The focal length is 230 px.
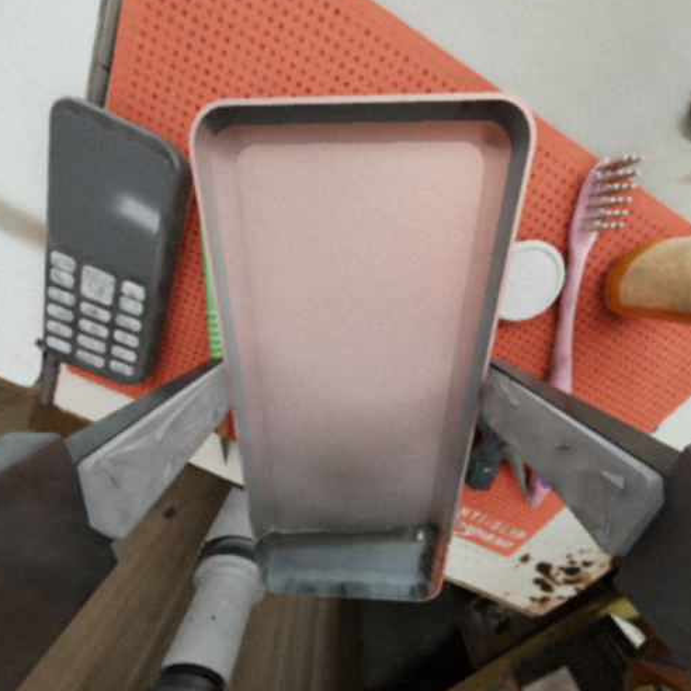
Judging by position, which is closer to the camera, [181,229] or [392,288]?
[392,288]

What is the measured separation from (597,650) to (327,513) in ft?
1.658

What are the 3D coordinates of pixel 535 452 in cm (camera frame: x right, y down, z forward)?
(3.8, 2.1, 4.6)

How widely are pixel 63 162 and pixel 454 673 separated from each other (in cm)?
101.8

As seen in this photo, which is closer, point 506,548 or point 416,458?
point 416,458

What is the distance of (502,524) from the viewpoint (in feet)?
0.499

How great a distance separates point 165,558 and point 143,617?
0.421 feet

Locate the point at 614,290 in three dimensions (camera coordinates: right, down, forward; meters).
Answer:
(0.114, -0.024, 0.099)

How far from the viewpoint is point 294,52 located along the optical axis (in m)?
0.080

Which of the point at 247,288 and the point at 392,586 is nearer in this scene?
the point at 247,288

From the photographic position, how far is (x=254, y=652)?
66.6 cm

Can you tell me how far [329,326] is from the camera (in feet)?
0.213

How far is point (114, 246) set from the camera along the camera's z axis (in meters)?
0.089

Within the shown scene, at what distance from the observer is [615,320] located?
4.32 inches

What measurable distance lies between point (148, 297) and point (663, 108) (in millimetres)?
217

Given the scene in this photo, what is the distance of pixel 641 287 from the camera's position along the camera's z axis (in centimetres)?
9.0

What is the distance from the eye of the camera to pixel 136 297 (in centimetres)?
9.5
